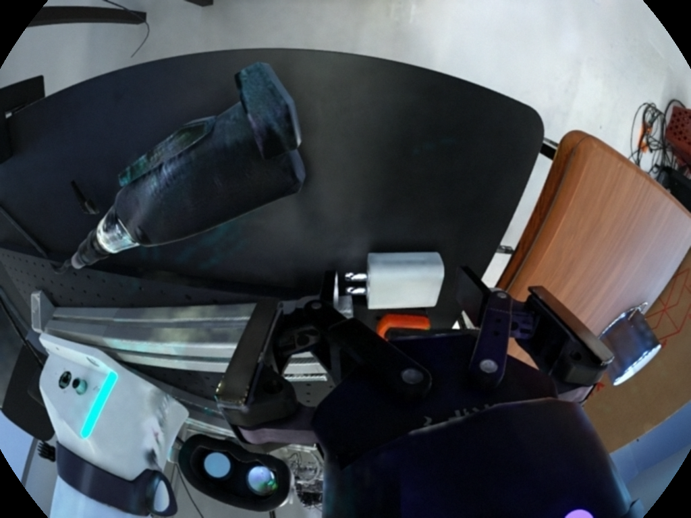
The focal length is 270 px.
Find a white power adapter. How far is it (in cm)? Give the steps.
Location: (393, 284)
Edge pixels: (350, 281), (443, 279)
Span in pixels = √((443 − 350)² + (281 − 279)²) = 93 px
Real span ≈ 5.9 cm
Distance = focal length × real span ÷ span in pixels = 270 × 5.9 ÷ 93 = 17.1 cm
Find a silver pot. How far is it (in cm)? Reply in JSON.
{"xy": [640, 347], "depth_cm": 17.6}
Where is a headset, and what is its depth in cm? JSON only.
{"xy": [223, 463], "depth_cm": 32.7}
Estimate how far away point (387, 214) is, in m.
0.162
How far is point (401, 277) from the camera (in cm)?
16.3
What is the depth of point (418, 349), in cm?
9.2
